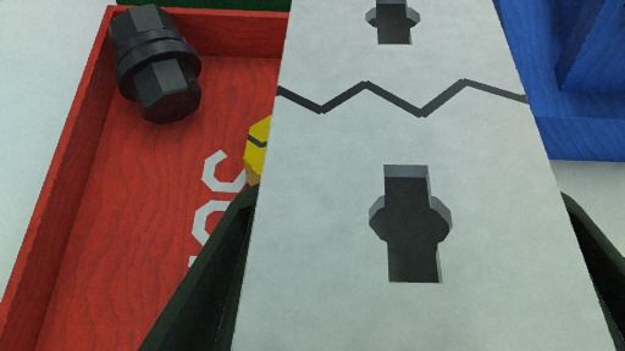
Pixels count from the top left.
What distance along the pointing axis separates the jaws from the black faceted cylinder at (159, 62), in cm? 13.6
In which lateral direction, left or right, does the black faceted cylinder at (159, 62) sit relative to the gripper? left
